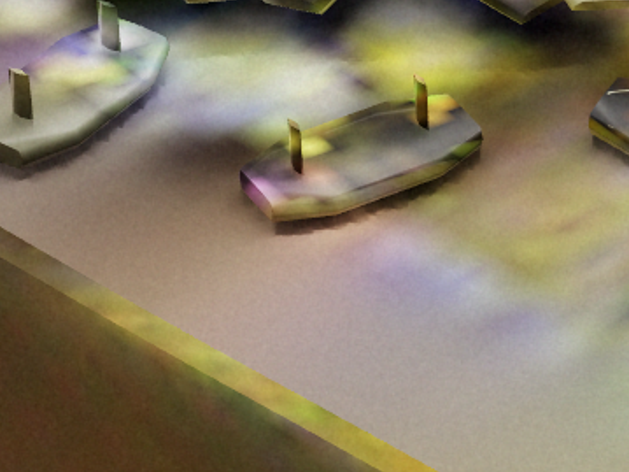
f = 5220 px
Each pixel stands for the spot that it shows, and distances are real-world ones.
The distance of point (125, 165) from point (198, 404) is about 13.0 cm.
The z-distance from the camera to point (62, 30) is 59.8 cm.
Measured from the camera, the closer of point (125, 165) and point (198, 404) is point (198, 404).
